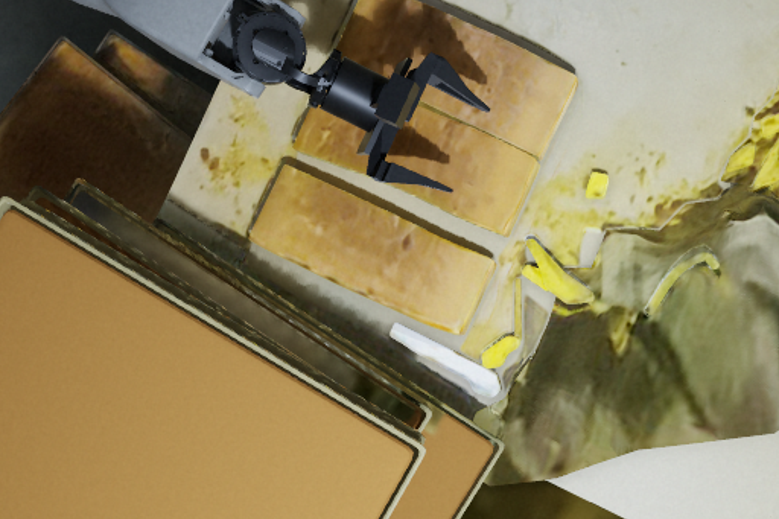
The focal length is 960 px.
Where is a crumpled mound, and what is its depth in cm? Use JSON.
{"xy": [712, 289], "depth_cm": 101.6}
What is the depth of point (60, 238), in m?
0.89
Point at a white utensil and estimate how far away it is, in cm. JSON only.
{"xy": [402, 334], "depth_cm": 111.7}
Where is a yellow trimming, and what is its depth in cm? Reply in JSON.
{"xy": [556, 277], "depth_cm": 108.7}
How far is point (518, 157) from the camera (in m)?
1.08
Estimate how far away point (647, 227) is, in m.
1.10
